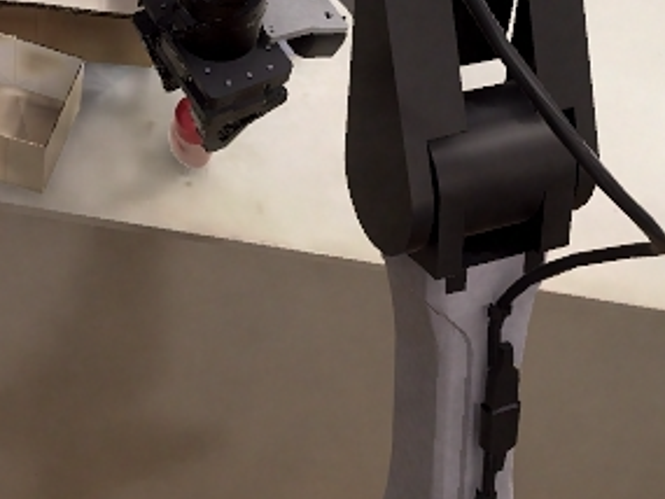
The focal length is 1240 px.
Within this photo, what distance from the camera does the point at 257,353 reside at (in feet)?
3.965

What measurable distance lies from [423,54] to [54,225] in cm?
58.8

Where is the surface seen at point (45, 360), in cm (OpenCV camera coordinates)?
(-29.4, 11.4, 125.0)

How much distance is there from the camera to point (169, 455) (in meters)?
1.467

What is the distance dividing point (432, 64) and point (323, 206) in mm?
447

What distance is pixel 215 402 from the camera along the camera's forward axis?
131.9 centimetres

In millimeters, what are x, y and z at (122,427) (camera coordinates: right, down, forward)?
(-239, 203, 1399)

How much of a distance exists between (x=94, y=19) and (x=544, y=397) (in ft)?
2.023

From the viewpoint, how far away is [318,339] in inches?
46.25

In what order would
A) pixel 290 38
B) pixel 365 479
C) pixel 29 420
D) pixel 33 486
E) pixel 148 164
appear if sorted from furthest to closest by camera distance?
pixel 33 486
pixel 365 479
pixel 29 420
pixel 148 164
pixel 290 38

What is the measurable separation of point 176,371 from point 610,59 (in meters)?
0.522

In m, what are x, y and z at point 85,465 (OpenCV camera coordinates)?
(-0.305, 0.266, 1.513)

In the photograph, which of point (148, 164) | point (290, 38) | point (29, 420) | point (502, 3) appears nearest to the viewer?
point (502, 3)

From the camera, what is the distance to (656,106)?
3.491 ft

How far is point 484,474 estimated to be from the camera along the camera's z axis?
23.60 inches

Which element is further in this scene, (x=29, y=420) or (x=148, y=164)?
(x=29, y=420)

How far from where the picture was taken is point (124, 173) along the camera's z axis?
2.990ft

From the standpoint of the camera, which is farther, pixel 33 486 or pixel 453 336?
pixel 33 486

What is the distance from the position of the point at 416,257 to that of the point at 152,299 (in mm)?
615

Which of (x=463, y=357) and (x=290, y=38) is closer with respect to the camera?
(x=463, y=357)

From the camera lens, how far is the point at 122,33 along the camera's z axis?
3.021 feet

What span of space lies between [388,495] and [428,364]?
0.349 feet

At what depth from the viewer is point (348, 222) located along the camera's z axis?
0.936 metres
